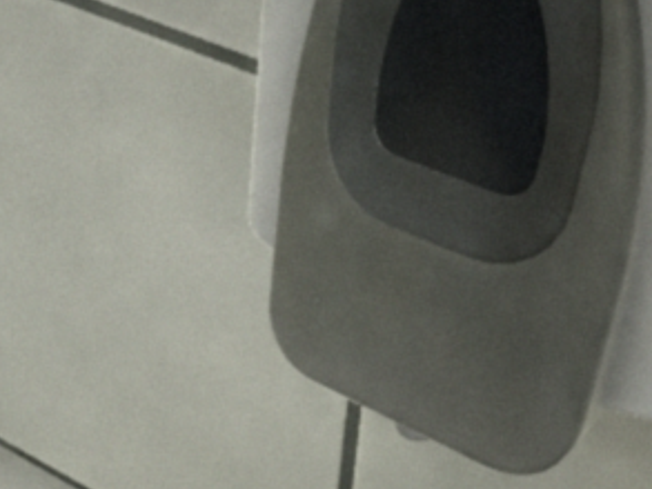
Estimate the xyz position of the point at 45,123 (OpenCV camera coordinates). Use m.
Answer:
(-0.094, -0.041, 0.561)

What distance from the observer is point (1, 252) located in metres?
0.604

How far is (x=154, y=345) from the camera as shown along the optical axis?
575mm

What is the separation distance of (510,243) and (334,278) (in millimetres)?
46

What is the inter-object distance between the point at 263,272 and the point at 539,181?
21.7 centimetres

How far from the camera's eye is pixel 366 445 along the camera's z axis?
0.536 m

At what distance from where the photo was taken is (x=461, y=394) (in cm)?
35.2

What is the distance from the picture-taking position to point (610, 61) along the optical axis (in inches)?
12.21

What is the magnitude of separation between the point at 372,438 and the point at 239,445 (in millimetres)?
59

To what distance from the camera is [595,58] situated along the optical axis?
0.309 metres

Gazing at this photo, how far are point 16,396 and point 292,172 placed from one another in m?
0.302

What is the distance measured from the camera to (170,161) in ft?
1.752

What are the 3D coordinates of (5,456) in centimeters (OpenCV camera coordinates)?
(-12.5, 8.3, 65.0)

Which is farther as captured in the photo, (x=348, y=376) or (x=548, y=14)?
(x=348, y=376)

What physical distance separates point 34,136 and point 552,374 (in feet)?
0.903

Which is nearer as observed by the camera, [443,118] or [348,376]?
[443,118]

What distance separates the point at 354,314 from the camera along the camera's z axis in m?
0.361

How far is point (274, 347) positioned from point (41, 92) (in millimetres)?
116

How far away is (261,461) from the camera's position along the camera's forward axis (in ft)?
1.863

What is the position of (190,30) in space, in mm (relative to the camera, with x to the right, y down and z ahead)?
(-41, -65, 506)
